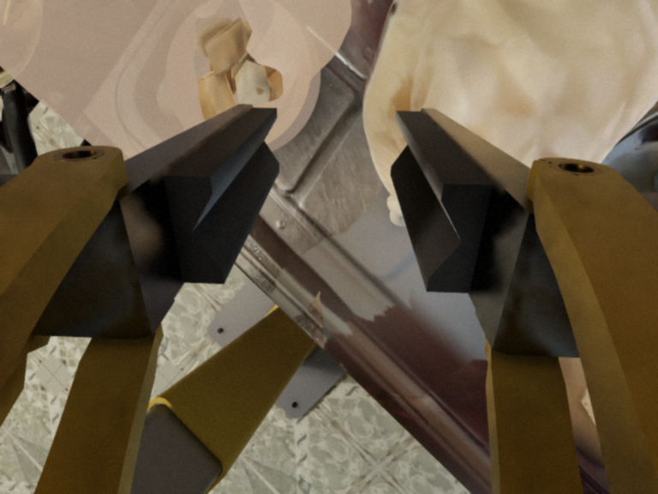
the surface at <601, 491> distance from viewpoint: 0.314 m.
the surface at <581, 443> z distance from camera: 0.353 m.
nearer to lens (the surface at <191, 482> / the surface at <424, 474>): The surface at <191, 482>.
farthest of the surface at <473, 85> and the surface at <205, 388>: The surface at <205, 388>.
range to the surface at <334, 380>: 1.312 m.
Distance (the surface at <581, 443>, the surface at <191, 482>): 0.477 m.
